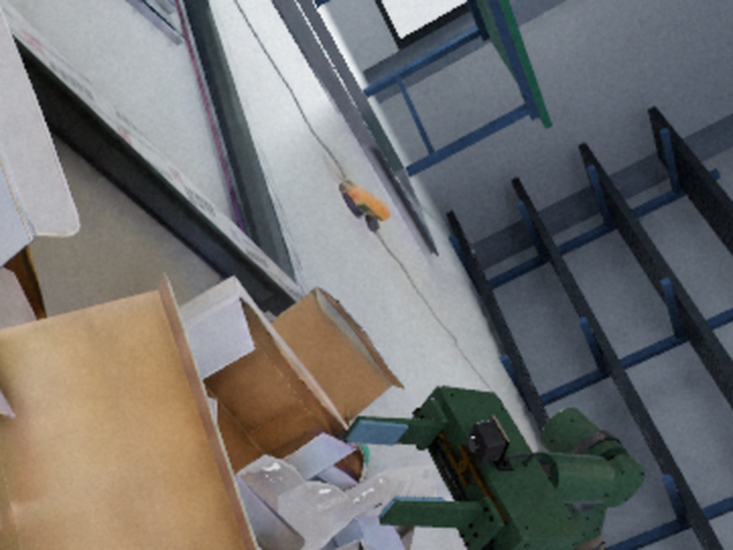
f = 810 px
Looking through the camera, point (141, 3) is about 120.9 centimeters away.
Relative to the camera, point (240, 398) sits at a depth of 81.0 centimeters.
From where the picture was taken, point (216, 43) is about 137.5 centimeters away.
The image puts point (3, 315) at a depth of 48.8 centimeters.
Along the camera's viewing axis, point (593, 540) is 80.6 centimeters out.
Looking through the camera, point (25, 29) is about 67.2 centimeters away.
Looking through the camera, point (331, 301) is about 89.1 centimeters away.
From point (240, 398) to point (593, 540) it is 39.2 centimeters.
